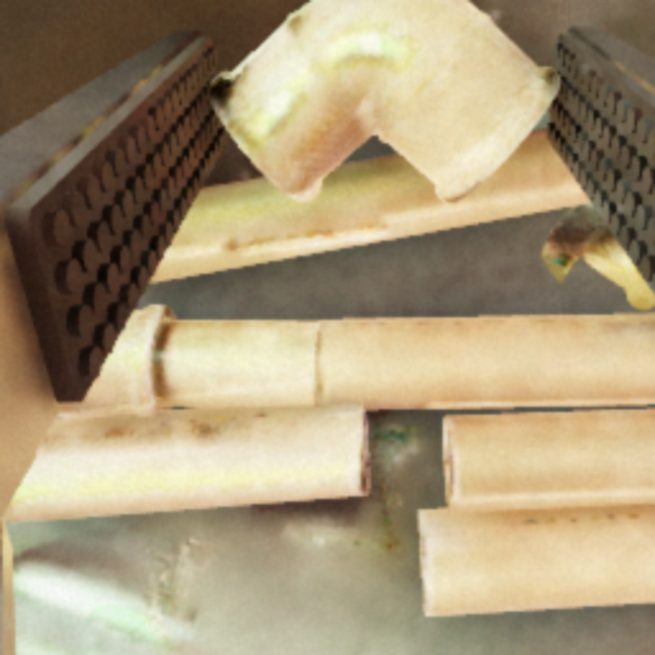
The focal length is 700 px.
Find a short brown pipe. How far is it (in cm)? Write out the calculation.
Position in the image: (315, 466)
Edges: (181, 409), (189, 508)
Apparent size = √((189 - 181)² + (508 - 409)²) = 99 px
Physical size ≈ 1.9 cm
Depth = focal length · physical size / apparent size = 700 · 1.9 / 99 = 13.4 cm
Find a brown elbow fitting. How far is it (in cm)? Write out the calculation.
Position in the image: (420, 93)
Edges: (285, 194), (474, 5)
Apparent size = √((474 - 285)² + (194 - 5)²) = 267 px
Physical size ≈ 4.3 cm
Depth = focal length · physical size / apparent size = 700 · 4.3 / 267 = 11.3 cm
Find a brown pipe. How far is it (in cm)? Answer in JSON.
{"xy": [605, 571], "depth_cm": 13.1}
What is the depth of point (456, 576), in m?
0.131
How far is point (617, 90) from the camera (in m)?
0.094
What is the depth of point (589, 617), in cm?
14.5
